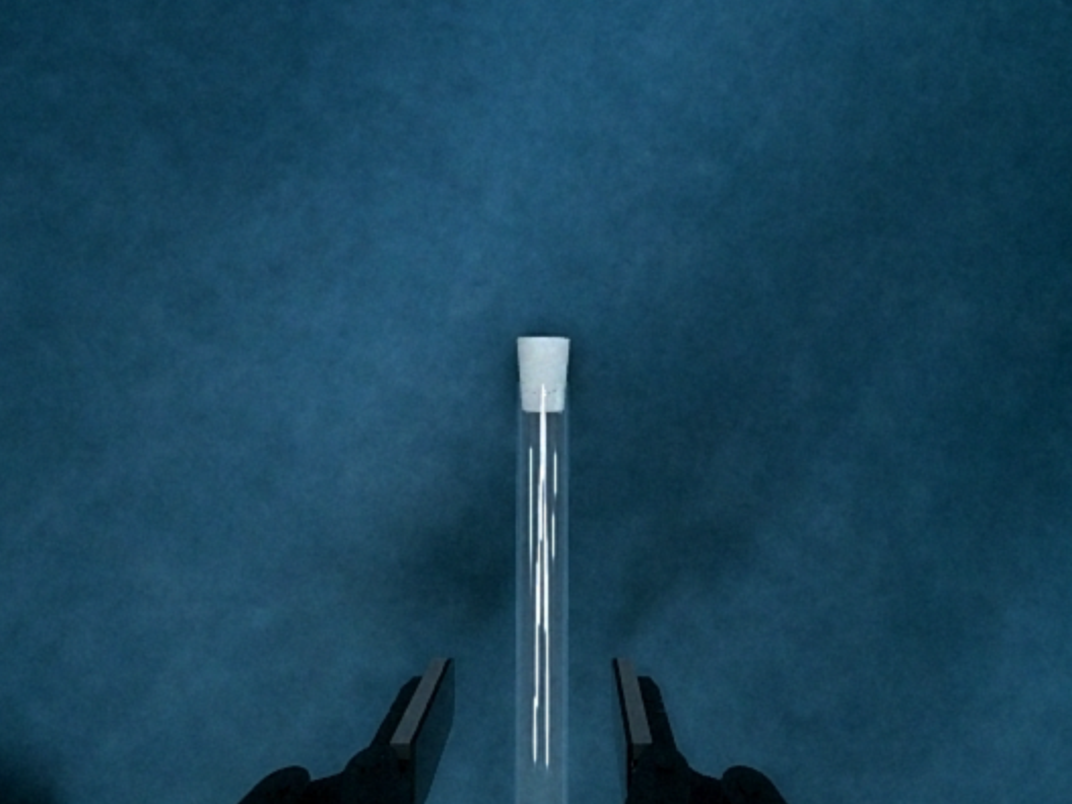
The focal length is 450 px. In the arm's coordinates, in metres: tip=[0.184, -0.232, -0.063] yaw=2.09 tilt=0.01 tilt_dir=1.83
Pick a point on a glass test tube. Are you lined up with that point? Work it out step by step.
Glass test tube: pixel (534, 543)
Where the gripper would land: (534, 666)
Error right in the image ≈ 0.000 m
Error up in the image ≈ 0.044 m
Image right, in the arm's axes = (cos(yaw), sin(yaw)) = (cos(2.09), sin(2.09)) = (-0.496, 0.868)
Image up, in the arm's axes = (-sin(yaw), cos(yaw)) = (-0.868, -0.496)
Move = error right · image right + error up · image up = 0.000 · (-0.496, 0.868) + 0.044 · (-0.868, -0.496) = (-0.038, -0.022) m
New position = tip + move = (0.184, -0.232) + (-0.038, -0.022) = (0.146, -0.254) m
Length of the move = √((-0.038)² + (-0.022)²) = 0.044 m
Lined up (within 0.02 m)? 0.044 ≥ 0.02, so no
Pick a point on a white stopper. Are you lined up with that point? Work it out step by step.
White stopper: pixel (534, 360)
Where the gripper would land: (534, 666)
Error right in the image ≈ -0.001 m
Error up in the image ≈ 0.110 m
Image right, in the arm's axes = (cos(yaw), sin(yaw)) = (cos(2.09), sin(2.09)) = (-0.496, 0.868)
Image up, in the arm's axes = (-sin(yaw), cos(yaw)) = (-0.868, -0.496)
Move = error right · image right + error up · image up = -0.001 · (-0.496, 0.868) + 0.110 · (-0.868, -0.496) = (-0.095, -0.055) m
New position = tip + move = (0.184, -0.232) + (-0.095, -0.055) = (0.089, -0.287) m
Length of the move = √((-0.095)² + (-0.055)²) = 0.110 m
Lined up (within 0.02 m)? 0.110 ≥ 0.02, so no
